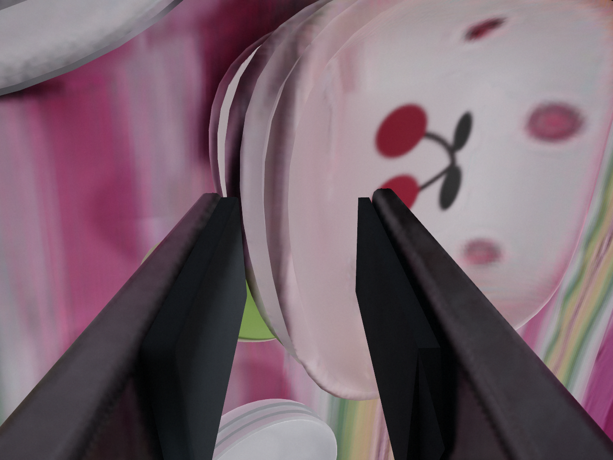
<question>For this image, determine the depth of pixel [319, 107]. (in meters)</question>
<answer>0.100</answer>
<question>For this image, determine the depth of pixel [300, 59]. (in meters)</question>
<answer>0.069</answer>
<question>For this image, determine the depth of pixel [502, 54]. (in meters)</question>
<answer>0.124</answer>
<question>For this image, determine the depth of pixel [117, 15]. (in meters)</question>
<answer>0.075</answer>
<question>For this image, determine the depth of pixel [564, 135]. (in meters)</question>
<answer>0.135</answer>
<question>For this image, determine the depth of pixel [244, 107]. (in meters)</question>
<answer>0.084</answer>
